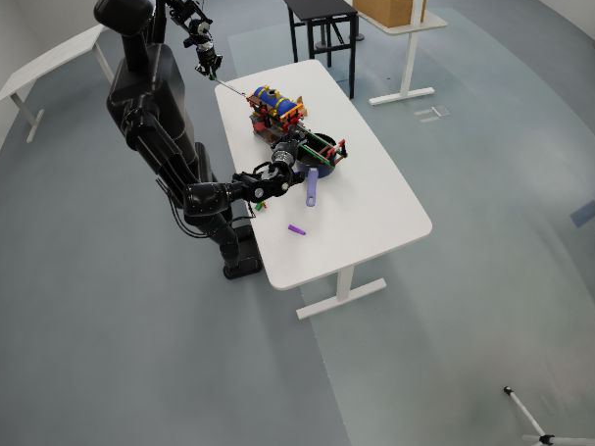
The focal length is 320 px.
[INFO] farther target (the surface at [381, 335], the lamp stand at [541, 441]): The surface at [381, 335].
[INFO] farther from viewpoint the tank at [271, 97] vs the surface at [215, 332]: The surface at [215, 332].
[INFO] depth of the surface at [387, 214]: 4 feet.
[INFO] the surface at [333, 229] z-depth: 4 feet.
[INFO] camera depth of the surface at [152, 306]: 6 feet.
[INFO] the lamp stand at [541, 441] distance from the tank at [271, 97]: 6 feet.
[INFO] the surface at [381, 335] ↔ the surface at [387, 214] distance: 3 feet.
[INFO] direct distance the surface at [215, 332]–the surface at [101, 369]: 3 feet.
